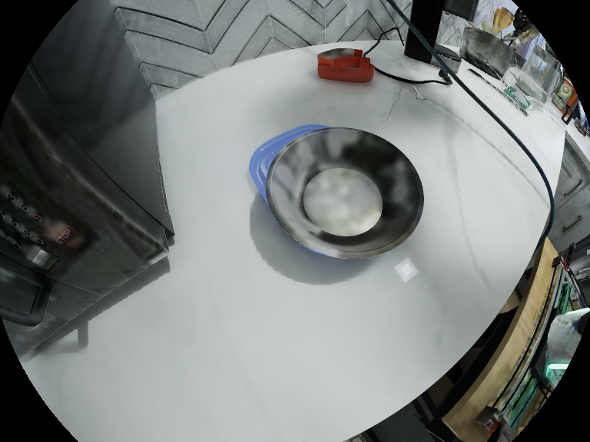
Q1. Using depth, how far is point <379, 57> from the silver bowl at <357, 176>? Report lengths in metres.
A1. 0.42 meters.

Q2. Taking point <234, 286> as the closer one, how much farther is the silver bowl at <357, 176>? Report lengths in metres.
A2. 0.03 meters.

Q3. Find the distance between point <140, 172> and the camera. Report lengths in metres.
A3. 0.16 meters.

